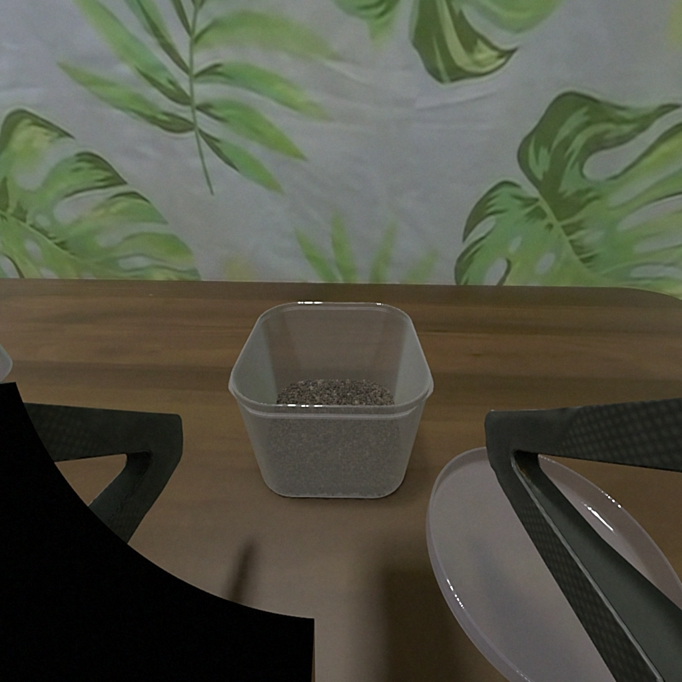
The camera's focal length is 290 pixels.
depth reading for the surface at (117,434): 2.5 inches
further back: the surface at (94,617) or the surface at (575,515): the surface at (575,515)
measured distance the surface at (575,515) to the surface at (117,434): 4.0 inches
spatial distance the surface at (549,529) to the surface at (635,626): 0.6 inches
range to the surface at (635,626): 1.8 inches
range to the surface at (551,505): 2.6 inches
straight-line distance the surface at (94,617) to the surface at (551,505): 3.2 inches
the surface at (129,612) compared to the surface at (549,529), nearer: the surface at (129,612)
